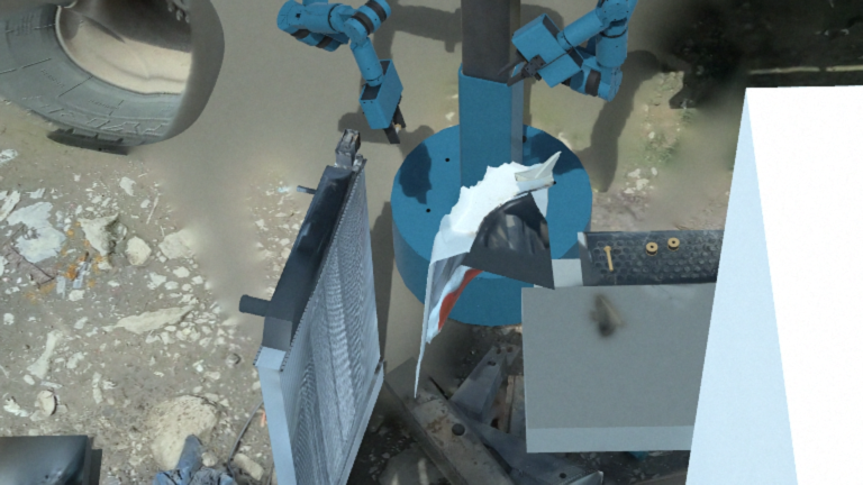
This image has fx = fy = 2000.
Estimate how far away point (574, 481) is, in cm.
521.3
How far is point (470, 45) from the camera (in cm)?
494.4
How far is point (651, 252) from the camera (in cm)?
452.5
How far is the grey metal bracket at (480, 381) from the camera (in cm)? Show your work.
Actual size ≈ 9.1 cm
Opposite edges: (468, 375), (497, 390)
Apparent size = √((497 − 468)² + (390 − 375)²) = 33 px
Depth = focal length × actual size / apparent size = 2000 × 9.1 / 33 = 551.5 cm
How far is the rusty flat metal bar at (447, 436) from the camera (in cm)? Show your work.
Actual size ≈ 11.7 cm
Opposite edges: (435, 448), (468, 418)
Apparent size = √((468 − 435)² + (448 − 418)²) = 45 px
Depth = focal length × actual size / apparent size = 2000 × 11.7 / 45 = 520.0 cm
